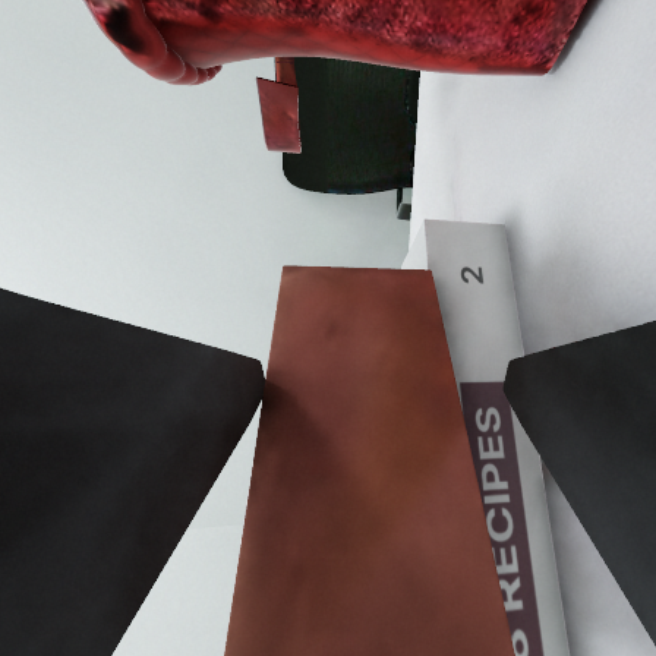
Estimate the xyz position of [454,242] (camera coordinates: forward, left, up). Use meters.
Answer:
(0.131, -0.065, 0.042)

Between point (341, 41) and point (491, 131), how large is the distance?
96 millimetres

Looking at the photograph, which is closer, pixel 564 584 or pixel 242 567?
pixel 242 567

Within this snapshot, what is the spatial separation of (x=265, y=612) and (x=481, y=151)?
0.712ft

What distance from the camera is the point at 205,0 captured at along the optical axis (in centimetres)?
9.8

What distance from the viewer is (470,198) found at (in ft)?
0.56

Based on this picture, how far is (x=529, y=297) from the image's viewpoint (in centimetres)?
11.4

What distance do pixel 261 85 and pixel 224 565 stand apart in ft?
5.28

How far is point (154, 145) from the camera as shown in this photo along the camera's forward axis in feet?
3.33

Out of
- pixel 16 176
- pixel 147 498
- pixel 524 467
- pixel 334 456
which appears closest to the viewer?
pixel 147 498

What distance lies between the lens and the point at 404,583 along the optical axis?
0.07 metres

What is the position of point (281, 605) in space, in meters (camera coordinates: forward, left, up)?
(0.073, 0.007, -0.061)

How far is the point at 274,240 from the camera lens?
107.5 cm

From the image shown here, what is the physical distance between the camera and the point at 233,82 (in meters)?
0.93

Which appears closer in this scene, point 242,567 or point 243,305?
point 242,567

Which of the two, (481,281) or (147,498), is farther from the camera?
(481,281)

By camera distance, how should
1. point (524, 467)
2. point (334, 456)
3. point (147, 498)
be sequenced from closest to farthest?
point (147, 498) < point (334, 456) < point (524, 467)

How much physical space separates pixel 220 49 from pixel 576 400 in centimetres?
16.4

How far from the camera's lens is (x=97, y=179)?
1.06 meters

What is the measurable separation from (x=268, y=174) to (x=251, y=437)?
1.01 metres

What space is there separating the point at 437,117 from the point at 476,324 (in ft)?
0.73

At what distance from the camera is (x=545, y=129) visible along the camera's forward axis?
101 mm

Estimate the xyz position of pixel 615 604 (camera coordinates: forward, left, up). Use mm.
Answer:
(77, -89, -83)
